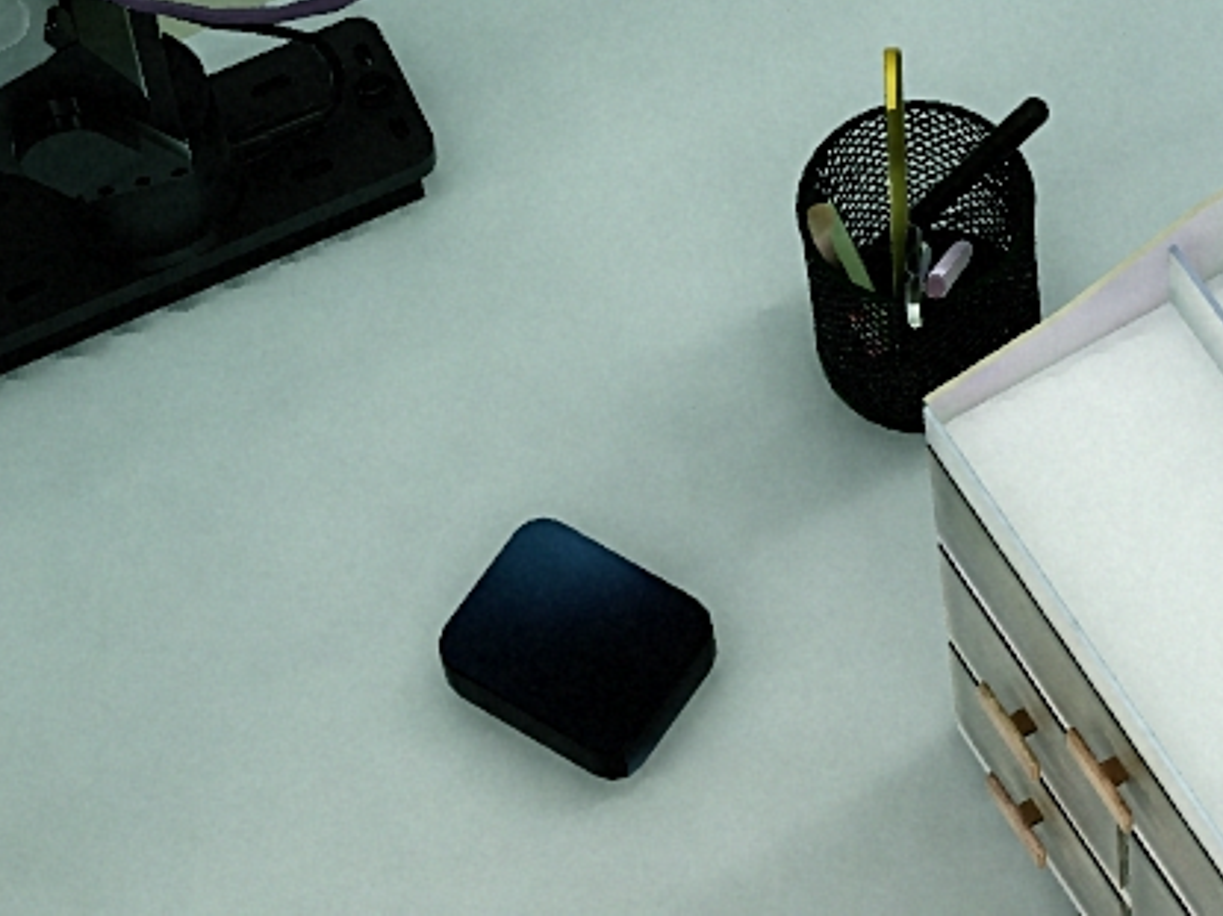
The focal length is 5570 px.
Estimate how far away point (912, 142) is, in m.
2.008
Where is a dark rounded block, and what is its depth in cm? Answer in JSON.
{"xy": [576, 628], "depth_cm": 188.2}
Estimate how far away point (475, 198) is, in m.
2.013
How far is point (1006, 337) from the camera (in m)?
1.911
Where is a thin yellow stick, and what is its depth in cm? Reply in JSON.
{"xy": [894, 128], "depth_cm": 189.8}
